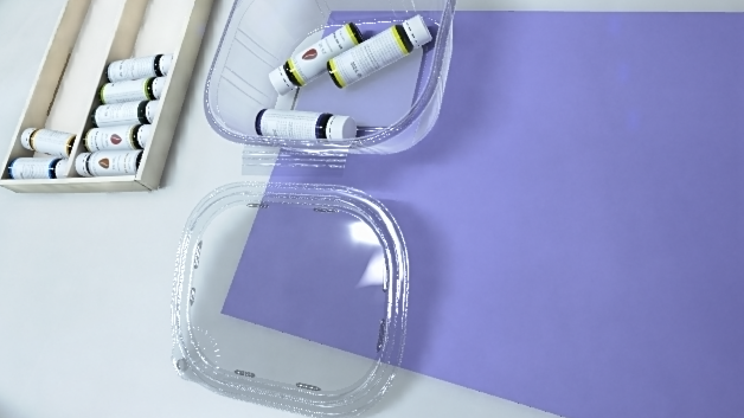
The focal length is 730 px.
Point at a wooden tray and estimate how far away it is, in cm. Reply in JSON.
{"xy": [171, 4], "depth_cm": 71.7}
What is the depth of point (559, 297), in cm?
41.4
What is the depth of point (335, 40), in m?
0.554
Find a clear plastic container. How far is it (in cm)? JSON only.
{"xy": [282, 268], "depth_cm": 48.3}
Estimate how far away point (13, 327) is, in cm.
61.8
